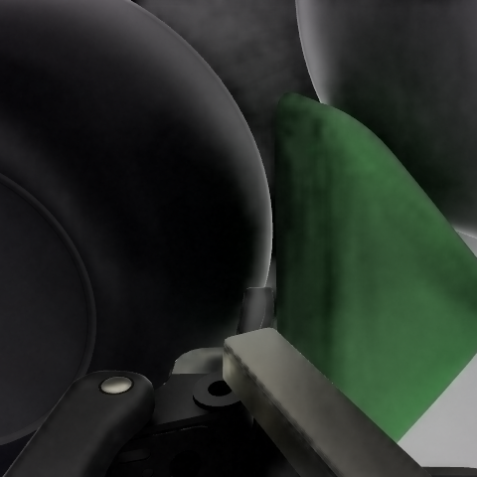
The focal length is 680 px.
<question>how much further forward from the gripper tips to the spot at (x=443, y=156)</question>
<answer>about 1.3 centimetres</answer>
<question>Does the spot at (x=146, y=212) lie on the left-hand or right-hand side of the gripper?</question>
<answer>left</answer>
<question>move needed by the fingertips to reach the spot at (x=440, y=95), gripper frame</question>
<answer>0.6 centimetres right / 5.3 centimetres up / 0.7 centimetres forward</answer>
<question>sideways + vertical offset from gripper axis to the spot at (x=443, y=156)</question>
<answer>0.9 centimetres right / 3.7 centimetres up</answer>
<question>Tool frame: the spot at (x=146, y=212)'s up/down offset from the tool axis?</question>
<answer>2.4 centimetres up</answer>
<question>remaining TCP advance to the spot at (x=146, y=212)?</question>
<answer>about 0.7 centimetres</answer>
